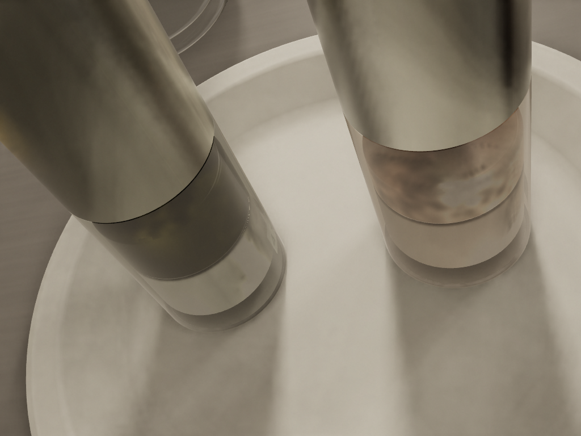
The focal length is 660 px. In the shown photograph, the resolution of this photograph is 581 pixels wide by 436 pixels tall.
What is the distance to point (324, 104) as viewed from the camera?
0.28 meters

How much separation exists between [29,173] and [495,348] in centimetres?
22.6

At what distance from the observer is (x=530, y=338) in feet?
0.67

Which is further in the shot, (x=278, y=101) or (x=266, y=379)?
(x=278, y=101)

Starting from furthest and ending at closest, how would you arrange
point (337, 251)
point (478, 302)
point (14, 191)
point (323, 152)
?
point (14, 191) > point (323, 152) > point (337, 251) > point (478, 302)

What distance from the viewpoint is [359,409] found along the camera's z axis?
20.6 cm

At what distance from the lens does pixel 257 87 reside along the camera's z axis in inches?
11.00

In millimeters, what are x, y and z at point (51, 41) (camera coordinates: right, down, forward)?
(-48, -35, 133)

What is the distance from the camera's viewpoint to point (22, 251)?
28.8 centimetres

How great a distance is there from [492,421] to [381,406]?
0.107 ft

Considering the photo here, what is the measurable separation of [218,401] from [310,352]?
3.5 centimetres

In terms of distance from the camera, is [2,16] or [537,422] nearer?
[2,16]

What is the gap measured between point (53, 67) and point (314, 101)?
0.511 ft

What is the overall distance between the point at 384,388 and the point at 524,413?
0.04m

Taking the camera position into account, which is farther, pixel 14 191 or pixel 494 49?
pixel 14 191

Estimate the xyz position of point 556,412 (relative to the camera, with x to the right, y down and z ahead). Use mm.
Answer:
(76, 55, 189)

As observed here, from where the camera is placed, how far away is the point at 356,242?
0.787 feet

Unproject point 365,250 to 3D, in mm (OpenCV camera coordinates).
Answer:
(27, 12, 237)

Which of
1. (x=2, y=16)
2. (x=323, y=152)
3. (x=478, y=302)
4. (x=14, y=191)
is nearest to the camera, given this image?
(x=2, y=16)

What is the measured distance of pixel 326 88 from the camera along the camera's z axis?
0.28m

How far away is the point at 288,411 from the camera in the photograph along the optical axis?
0.21 m

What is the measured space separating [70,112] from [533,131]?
0.17 meters

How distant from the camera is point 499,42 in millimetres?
141
